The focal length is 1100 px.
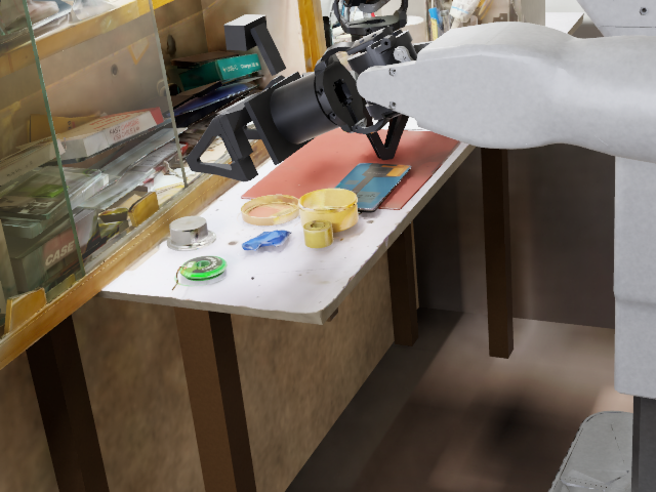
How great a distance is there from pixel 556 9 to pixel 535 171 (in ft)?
1.095

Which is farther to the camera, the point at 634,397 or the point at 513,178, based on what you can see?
the point at 513,178

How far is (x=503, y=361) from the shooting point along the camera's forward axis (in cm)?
223.8

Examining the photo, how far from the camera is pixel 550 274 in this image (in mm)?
2321

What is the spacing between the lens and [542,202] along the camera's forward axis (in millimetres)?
2261

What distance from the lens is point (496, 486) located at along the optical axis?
6.128 feet

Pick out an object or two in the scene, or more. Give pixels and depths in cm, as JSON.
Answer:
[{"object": "blue phone component", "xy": [380, 177], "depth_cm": 126.6}, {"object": "yellow jar", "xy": [333, 203], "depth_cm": 119.8}, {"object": "round yellow lid", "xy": [283, 209], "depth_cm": 122.6}, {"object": "blue cloth", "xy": [276, 241], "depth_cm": 112.9}, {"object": "teal box", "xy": [250, 64], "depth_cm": 154.1}]

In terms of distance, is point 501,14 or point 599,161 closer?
point 501,14

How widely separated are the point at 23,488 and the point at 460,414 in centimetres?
101.5

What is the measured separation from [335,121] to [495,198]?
113.3cm

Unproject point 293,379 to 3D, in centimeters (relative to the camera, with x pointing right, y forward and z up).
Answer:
(-5.9, 190.6, -23.1)

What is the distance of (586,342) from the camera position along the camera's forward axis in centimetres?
227.3

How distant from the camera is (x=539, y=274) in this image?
91.81 inches

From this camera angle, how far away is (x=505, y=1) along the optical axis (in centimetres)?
161.3

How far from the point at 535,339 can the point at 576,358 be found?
0.364 ft

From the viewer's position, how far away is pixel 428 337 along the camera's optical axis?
7.730ft

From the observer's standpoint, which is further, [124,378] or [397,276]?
[397,276]

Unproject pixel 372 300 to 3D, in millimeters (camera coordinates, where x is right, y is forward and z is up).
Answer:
(90, 2220, -111)
